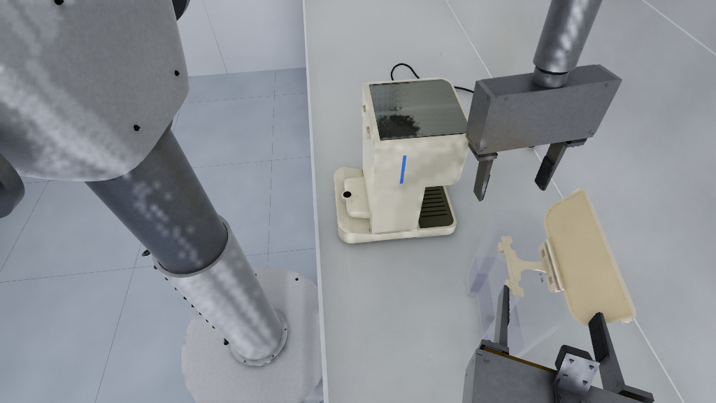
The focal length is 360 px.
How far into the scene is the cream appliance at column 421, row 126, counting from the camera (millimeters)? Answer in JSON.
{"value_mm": 611}

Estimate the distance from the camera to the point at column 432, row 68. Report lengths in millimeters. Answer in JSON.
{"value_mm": 1213}

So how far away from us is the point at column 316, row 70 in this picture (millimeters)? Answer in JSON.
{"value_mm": 1217}

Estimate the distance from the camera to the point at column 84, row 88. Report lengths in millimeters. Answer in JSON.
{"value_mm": 345}

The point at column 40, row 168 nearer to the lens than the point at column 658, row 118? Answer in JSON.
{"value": true}

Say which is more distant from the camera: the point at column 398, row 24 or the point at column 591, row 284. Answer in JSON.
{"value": "point at column 398, row 24"}

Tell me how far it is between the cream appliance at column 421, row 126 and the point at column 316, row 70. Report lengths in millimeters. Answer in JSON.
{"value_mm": 726}

